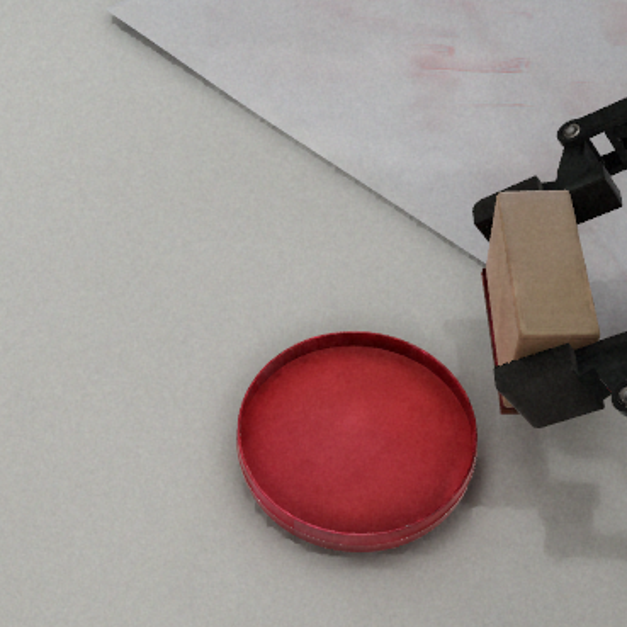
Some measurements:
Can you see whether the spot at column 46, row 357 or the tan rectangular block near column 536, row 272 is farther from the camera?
spot at column 46, row 357
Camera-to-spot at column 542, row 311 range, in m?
0.231
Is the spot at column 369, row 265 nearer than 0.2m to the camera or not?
No.
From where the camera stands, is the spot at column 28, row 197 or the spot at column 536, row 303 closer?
spot at column 536, row 303
